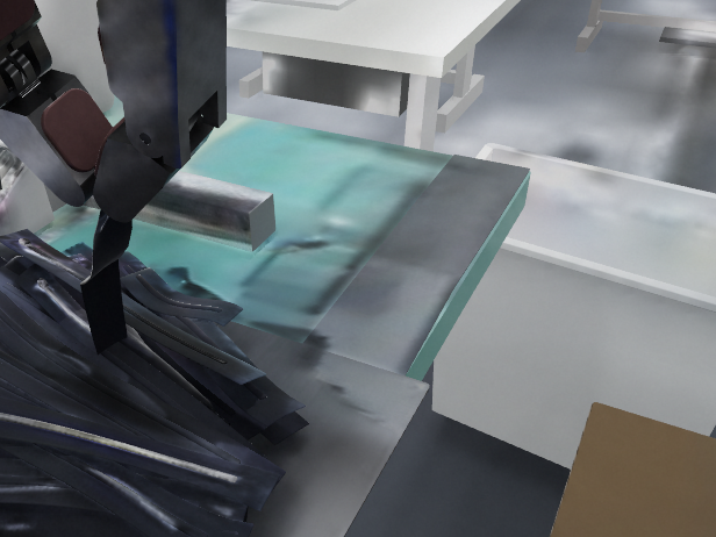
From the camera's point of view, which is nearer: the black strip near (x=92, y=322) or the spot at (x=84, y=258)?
the black strip near (x=92, y=322)
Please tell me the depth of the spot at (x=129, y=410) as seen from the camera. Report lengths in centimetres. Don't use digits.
forty-four centimetres
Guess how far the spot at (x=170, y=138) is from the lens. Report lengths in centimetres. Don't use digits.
twenty-seven centimetres
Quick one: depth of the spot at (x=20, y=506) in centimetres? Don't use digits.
forty centimetres
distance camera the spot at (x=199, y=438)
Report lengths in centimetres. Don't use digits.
forty-three centimetres
